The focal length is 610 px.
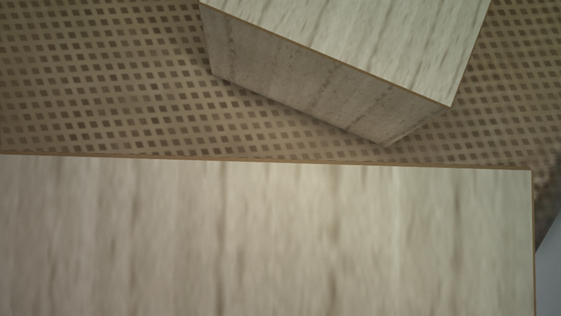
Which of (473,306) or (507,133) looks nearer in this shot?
(473,306)

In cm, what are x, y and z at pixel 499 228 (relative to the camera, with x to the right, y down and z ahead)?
(3.0, 1.0, 8.4)

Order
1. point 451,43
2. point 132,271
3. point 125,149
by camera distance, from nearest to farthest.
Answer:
point 132,271 < point 451,43 < point 125,149

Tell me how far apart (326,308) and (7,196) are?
4.5cm

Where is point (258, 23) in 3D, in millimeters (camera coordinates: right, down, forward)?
(-7, -41, 184)

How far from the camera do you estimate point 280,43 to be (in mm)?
189

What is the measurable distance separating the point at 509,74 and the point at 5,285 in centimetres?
24.7

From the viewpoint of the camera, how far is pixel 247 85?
260 mm

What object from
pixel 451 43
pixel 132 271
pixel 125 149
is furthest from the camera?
pixel 125 149

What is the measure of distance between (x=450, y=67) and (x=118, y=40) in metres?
0.149

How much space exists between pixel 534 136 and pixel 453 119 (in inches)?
1.49

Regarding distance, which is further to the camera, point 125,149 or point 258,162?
point 125,149

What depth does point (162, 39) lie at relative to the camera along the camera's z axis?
268 mm

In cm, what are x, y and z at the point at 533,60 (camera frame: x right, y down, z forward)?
(11.5, -4.4, 27.8)

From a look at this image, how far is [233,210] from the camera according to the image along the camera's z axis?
0.083m

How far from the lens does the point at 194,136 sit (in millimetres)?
264

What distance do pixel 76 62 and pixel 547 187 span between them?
0.215 metres

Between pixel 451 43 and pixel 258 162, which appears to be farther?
pixel 451 43

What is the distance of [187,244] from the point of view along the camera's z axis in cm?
8.2

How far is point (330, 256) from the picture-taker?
0.083m

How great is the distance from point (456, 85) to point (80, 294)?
138 millimetres

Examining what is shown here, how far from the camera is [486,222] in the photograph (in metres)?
0.084

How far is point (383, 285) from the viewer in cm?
8.3
